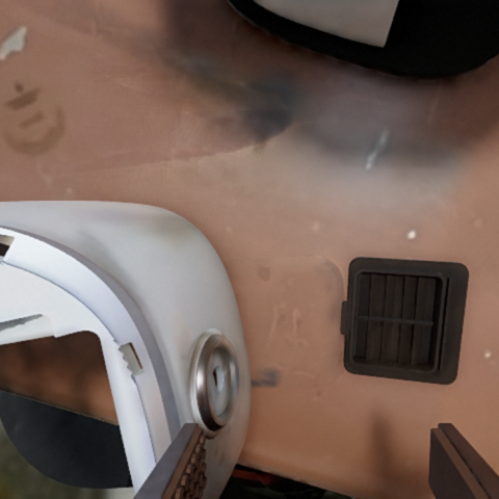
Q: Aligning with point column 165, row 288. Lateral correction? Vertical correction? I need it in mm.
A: 68 millimeters to the left, 46 millimeters up
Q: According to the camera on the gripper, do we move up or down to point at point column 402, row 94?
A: up
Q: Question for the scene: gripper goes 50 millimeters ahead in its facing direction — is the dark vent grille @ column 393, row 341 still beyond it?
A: yes
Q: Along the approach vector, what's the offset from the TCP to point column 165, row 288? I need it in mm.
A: 34 millimeters
